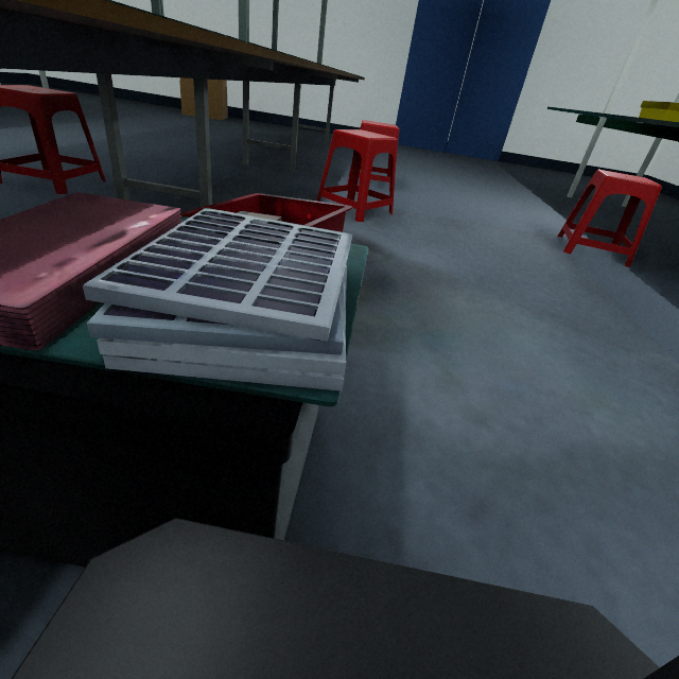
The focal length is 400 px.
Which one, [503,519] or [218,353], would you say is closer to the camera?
[218,353]

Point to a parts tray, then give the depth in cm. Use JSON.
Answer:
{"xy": [168, 351], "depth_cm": 42.3}

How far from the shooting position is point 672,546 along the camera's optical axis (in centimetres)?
80.8

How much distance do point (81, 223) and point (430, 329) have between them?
1.090 metres

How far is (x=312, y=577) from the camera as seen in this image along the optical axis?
1.403 ft

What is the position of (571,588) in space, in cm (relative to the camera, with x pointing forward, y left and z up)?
(71.0, -41.4, -44.4)

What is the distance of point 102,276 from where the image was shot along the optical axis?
1.425 ft

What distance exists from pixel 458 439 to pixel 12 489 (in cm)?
86.0

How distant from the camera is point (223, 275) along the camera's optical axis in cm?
48.9

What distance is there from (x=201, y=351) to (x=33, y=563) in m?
0.520

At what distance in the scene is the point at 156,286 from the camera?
439 millimetres

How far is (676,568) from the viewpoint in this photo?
2.527 ft

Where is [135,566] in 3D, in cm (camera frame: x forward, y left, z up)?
(41.4, 21.2, -23.5)

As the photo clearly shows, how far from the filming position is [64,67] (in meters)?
0.898

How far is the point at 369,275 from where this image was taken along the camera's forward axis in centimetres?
175.1

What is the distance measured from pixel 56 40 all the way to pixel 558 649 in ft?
4.457

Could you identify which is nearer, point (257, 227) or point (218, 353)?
point (218, 353)

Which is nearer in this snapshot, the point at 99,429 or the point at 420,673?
the point at 420,673
